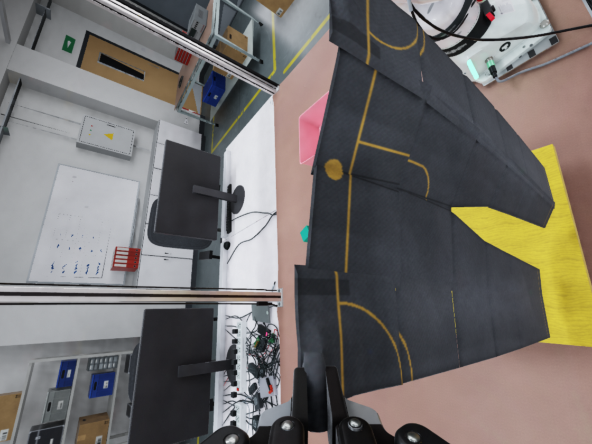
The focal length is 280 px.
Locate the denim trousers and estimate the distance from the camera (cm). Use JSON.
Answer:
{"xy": [413, 183], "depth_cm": 23.5}

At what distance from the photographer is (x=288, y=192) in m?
1.404

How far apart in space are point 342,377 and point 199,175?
5.892 ft

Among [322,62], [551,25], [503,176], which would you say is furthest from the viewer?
[322,62]

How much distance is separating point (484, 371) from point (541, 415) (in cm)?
11.0

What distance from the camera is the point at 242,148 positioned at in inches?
78.50

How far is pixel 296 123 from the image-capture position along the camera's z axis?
145.2 cm

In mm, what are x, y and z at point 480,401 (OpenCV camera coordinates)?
(413, 403, 619)

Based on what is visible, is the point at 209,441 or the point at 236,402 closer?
the point at 209,441

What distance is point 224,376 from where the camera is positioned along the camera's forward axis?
5.344ft

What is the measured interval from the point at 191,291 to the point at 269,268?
1.524ft

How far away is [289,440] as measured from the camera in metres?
0.093

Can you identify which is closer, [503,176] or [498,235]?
[503,176]

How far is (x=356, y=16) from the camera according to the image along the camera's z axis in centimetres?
18.1

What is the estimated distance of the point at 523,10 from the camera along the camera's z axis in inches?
23.99

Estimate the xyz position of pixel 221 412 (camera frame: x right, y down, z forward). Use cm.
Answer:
(-41.4, 106.2, 157.1)

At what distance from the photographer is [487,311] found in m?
0.305

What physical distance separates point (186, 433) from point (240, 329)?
510 millimetres
